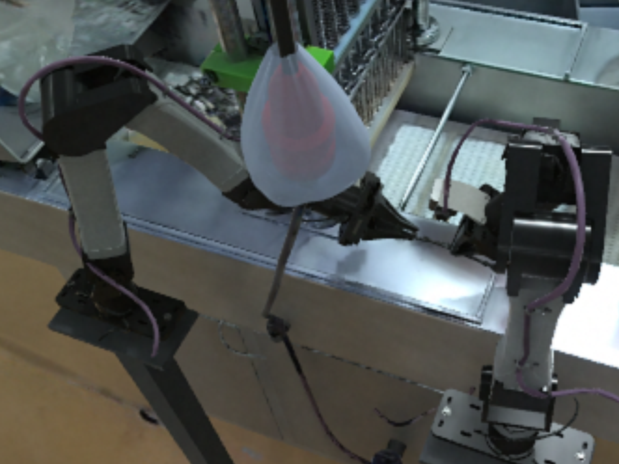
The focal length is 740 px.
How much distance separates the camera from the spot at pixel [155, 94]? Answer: The depth is 0.85m.
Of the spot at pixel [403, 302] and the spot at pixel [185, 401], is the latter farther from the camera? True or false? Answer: true
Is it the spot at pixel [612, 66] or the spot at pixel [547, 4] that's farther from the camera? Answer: The farther one is the spot at pixel [547, 4].
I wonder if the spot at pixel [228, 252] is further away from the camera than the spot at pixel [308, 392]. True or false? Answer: false
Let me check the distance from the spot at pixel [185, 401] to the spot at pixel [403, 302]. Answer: Somewhere around 0.49m.
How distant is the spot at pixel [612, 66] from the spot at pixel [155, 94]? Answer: Estimated: 0.95m.
